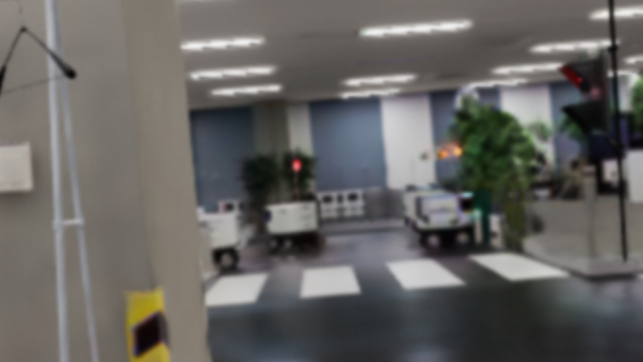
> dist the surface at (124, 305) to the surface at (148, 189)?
0.32 m
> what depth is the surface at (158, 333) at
2.00 m
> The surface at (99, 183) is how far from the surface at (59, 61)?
0.44 m
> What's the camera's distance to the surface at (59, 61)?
1.66 m
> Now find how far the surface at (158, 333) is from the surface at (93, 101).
0.64 m
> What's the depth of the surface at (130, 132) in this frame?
2.01 m
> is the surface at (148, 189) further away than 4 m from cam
No
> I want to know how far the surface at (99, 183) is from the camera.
2.01 m
